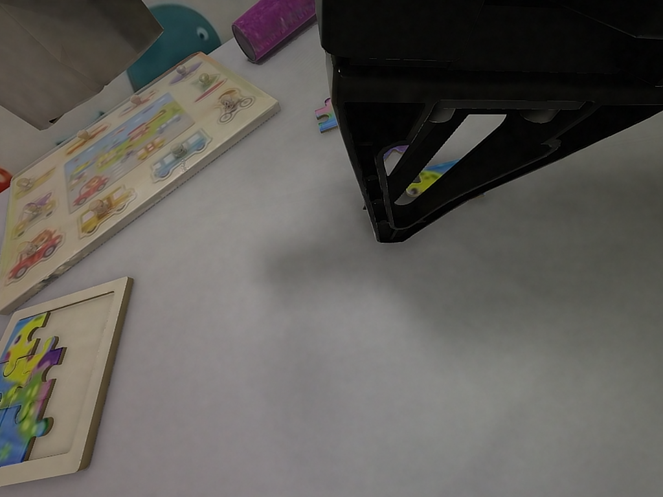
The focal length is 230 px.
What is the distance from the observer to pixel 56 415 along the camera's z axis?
13.4 cm

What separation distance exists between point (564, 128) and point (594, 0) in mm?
36

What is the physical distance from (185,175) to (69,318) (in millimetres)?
136

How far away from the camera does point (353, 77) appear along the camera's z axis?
1.33 inches

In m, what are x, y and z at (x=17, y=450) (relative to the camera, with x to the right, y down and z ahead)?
(-0.177, 0.113, 0.128)

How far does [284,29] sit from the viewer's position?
0.26 m

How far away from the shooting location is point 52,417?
0.13 m

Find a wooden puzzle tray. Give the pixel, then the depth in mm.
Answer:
(81,394), 136 mm

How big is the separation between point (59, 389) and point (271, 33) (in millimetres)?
364

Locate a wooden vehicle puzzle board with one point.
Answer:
(214, 101)

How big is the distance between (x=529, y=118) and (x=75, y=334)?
0.845ft

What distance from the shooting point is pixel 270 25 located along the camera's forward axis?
0.827ft

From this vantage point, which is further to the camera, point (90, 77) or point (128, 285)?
point (128, 285)

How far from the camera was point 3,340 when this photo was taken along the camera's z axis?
16.9 centimetres

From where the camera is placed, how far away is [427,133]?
0.09 metres

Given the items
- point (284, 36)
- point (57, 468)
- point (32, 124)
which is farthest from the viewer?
point (284, 36)

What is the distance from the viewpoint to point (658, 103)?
4.0 centimetres

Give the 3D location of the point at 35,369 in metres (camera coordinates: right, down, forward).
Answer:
(-0.195, 0.079, 0.150)
